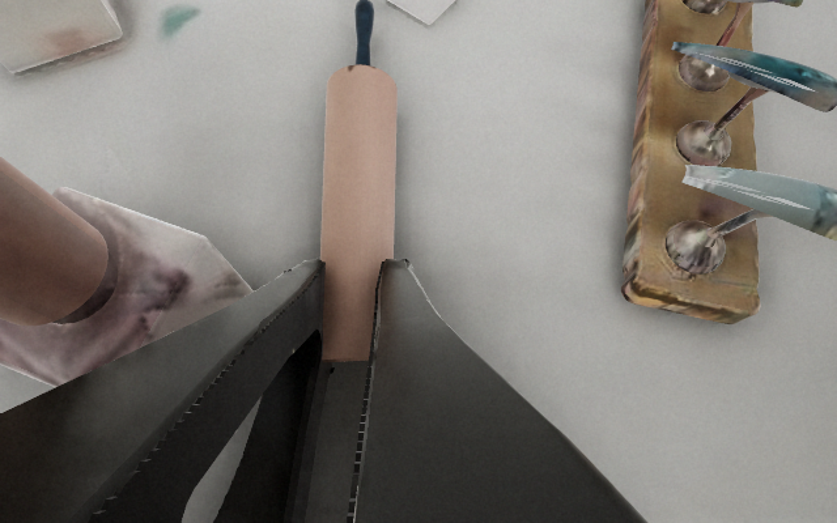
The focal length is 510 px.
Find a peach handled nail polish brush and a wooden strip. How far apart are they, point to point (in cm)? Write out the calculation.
Peach handled nail polish brush: at (361, 236), depth ~ 9.3 cm
Wooden strip: at (712, 190), depth ~ 7.9 cm
Difference across the image ~ 5.6 cm
Depth difference = 9.3 - 7.9 = 1.4 cm
Straight-line distance = sqrt(difference across the image**2 + depth difference**2) = sqrt(5.6**2 + 1.4**2) = 5.8 cm
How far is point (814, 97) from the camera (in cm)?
8.6
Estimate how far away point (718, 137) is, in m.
0.104
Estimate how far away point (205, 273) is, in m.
0.081
